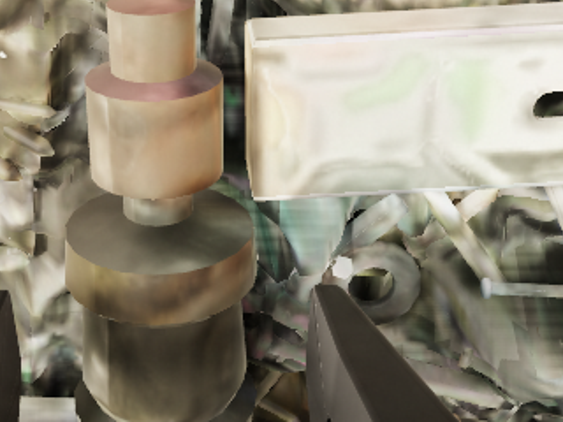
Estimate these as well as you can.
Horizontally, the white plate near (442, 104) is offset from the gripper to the right.
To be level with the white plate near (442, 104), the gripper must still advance 0.8cm.
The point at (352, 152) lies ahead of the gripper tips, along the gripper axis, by 0.7cm.
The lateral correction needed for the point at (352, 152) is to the right.
